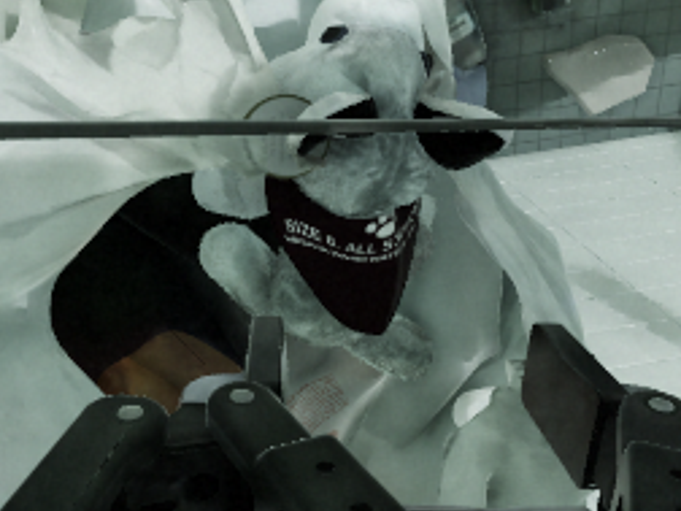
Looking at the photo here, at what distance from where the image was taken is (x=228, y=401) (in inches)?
4.42

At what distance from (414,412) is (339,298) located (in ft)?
0.297

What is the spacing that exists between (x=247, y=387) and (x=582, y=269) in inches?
36.85

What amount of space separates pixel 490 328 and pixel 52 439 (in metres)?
0.201

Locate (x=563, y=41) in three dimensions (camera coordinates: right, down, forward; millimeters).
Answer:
(428, -410, 1362)

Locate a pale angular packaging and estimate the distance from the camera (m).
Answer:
[598, 77], 1.391 m

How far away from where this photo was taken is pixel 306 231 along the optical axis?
0.821ft

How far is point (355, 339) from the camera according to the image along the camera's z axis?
288 mm

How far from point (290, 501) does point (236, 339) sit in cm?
30.3

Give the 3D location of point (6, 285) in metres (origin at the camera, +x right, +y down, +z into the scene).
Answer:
(-0.115, 0.010, 0.226)

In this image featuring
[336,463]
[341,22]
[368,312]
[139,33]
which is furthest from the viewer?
[368,312]

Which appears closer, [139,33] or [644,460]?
[644,460]

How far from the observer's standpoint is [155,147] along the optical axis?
21.0 centimetres

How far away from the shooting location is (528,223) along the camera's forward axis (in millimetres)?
267

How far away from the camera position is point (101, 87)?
0.199m

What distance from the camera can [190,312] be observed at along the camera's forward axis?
0.350 metres

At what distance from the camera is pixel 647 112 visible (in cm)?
145.6

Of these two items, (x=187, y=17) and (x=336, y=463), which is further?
(x=187, y=17)
